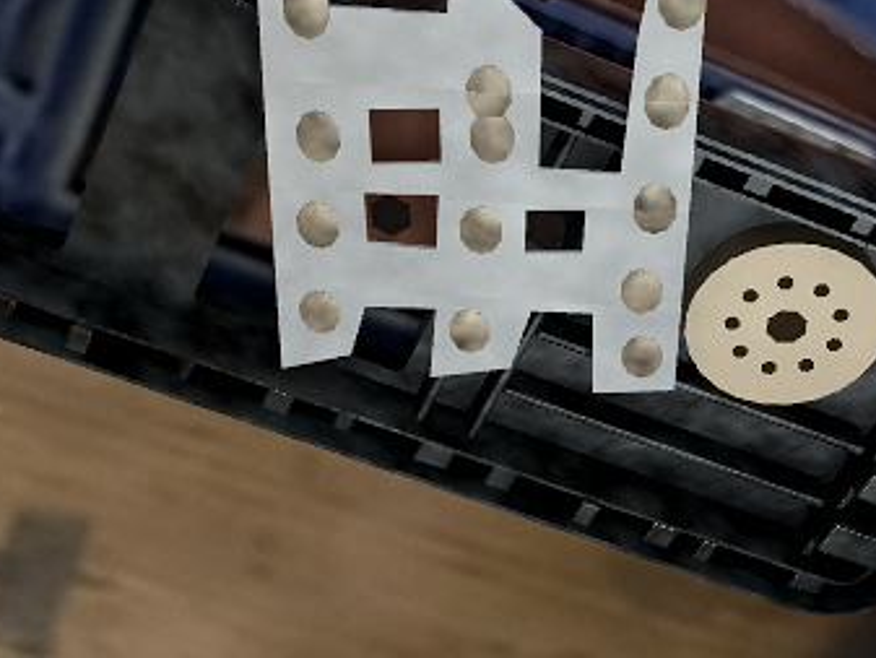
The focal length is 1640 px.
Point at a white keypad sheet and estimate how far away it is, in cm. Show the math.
Pixel: (638, 284)
Edge pixels: (265, 98), (696, 119)
Size in pixels = √((696 − 265)² + (119 − 98)²) = 432 px
Physical size ≈ 3.2 cm
Distance from the camera = focal length × physical size / size in pixels = 1640 × 3.2 / 432 = 12.1 cm
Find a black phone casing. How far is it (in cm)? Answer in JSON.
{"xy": [822, 453], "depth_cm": 15.0}
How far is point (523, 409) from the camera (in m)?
0.149
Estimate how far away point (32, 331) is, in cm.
14.0
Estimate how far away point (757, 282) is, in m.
0.137
